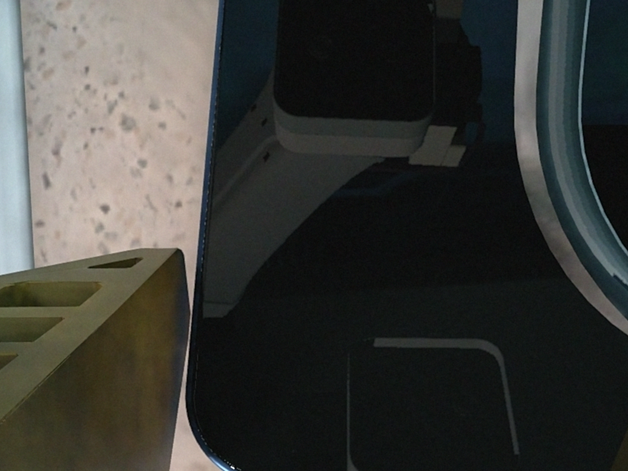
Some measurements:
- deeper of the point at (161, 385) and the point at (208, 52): The point at (208, 52).
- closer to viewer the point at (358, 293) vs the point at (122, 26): The point at (358, 293).
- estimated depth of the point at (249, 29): 12.1 cm.
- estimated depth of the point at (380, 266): 10.8 cm.
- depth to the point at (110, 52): 16.7 cm.
